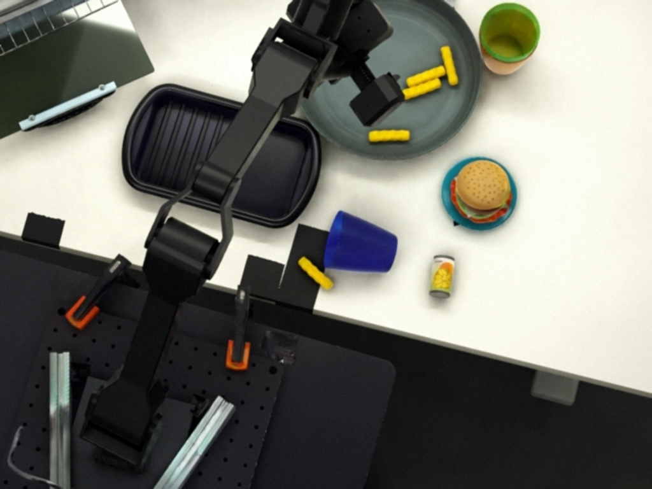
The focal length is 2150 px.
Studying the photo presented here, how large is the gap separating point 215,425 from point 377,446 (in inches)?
32.89

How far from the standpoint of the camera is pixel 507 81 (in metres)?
2.866

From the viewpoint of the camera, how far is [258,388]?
2719 mm

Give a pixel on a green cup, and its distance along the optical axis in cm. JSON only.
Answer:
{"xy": [514, 28], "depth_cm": 284.4}

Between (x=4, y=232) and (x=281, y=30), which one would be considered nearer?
(x=281, y=30)

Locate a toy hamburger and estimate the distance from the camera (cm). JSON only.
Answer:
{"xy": [482, 189], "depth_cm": 275.0}

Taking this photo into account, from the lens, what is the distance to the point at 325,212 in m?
2.810

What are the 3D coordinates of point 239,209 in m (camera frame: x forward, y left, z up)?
(2.776, 0.112, 0.046)

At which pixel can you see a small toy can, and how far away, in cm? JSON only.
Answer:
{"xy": [443, 289], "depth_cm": 275.6}

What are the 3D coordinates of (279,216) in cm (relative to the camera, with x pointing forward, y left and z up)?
(280.4, 6.0, 3.7)

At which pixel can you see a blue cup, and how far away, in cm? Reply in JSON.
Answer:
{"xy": [356, 249], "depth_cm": 272.7}

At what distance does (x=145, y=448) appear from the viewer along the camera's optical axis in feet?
8.426

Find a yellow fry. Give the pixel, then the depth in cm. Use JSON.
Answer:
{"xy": [444, 54], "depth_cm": 285.3}

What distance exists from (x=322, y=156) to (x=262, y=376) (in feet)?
1.023

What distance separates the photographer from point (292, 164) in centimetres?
282.4

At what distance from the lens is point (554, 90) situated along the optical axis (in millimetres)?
2864

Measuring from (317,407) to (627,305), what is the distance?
425 millimetres

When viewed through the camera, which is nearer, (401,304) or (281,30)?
(281,30)

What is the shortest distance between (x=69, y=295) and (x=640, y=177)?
0.764 m

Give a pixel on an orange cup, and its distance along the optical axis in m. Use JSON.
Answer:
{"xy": [498, 64], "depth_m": 2.803}

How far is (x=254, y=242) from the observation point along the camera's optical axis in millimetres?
2797

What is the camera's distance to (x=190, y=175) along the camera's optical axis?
2.814m
